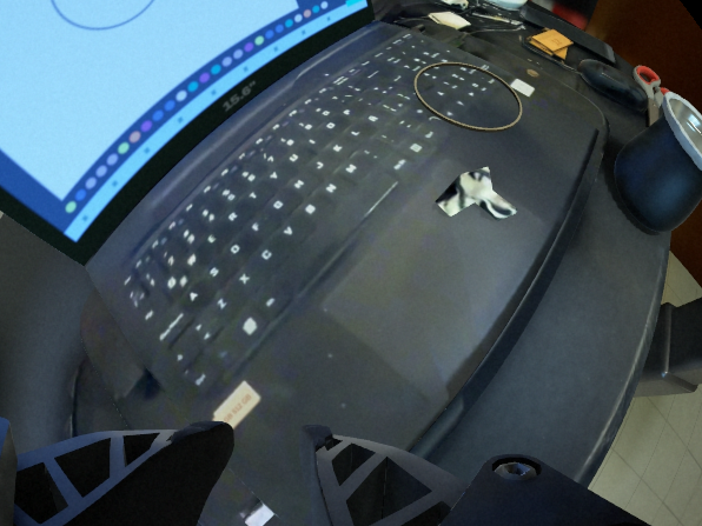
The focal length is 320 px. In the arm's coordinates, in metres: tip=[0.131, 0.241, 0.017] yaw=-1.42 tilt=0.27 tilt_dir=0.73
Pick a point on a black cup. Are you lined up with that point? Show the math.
Black cup: at (659, 181)
Where the gripper would land: (305, 425)
Error right in the picture ≈ 0.262 m
Error up in the picture ≈ 0.135 m
Picture right, in the arm's axes = (cos(yaw), sin(yaw)) = (cos(-1.42), sin(-1.42)) = (0.150, -0.989)
Picture up, in the arm's axes = (-sin(yaw), cos(yaw)) = (0.989, 0.150)
Move = error right × picture right + error up × picture up = 0.262 × (0.150, -0.989) + 0.135 × (0.989, 0.150) = (0.173, -0.239) m
Target = tip + move = (0.131, 0.241) + (0.173, -0.239) = (0.304, 0.002) m
Distance to move = √(0.173² + (-0.239)²) = 0.295 m
Lined up (within 0.02 m)? 0.295 ≥ 0.02, so no
